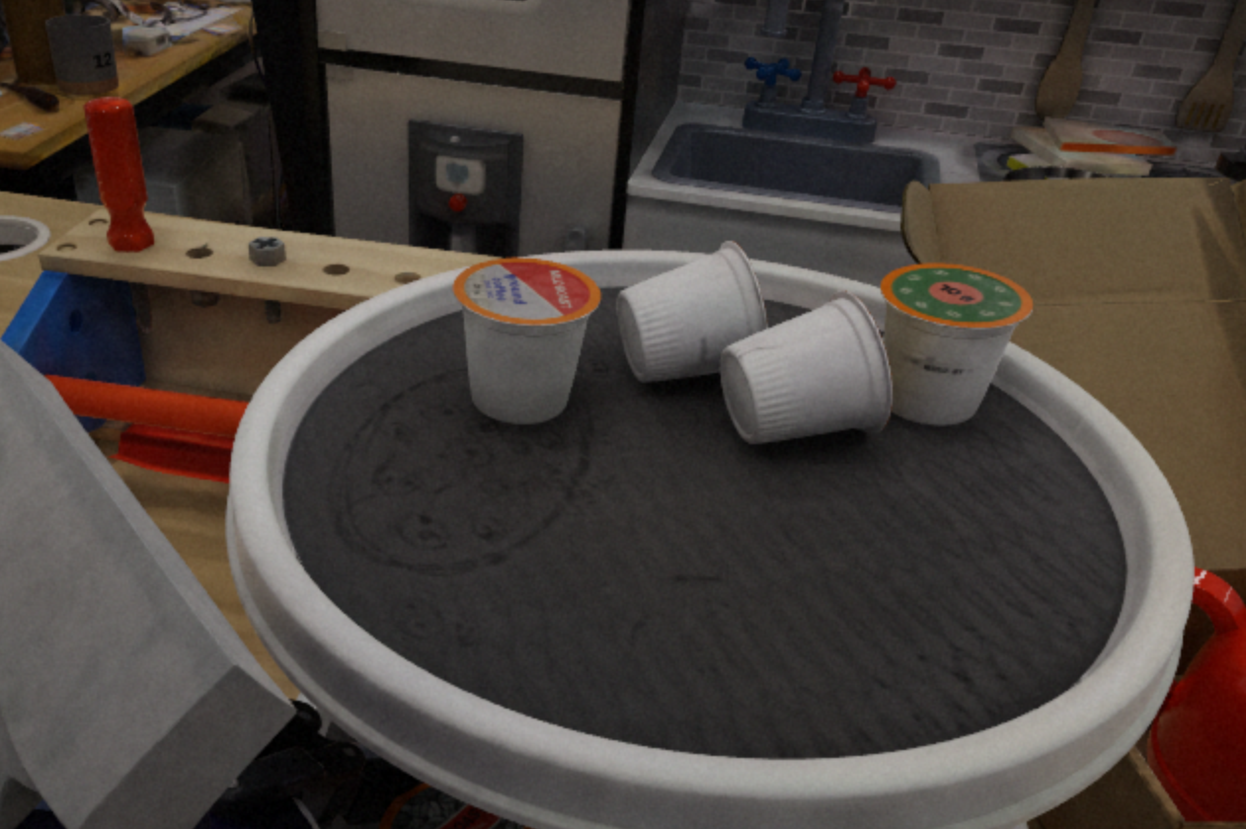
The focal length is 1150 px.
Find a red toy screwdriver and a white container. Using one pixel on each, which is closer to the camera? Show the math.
Red toy screwdriver: pixel (125, 164), depth: about 61.4 cm
White container: pixel (504, 350), depth: about 38.6 cm
Depths: 38.6 < 61.4
Closer to the camera: white container
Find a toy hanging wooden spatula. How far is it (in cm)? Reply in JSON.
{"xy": [1197, 111], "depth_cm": 110.9}
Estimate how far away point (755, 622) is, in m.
0.327
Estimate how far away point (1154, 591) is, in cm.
32.3
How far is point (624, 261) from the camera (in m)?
0.491
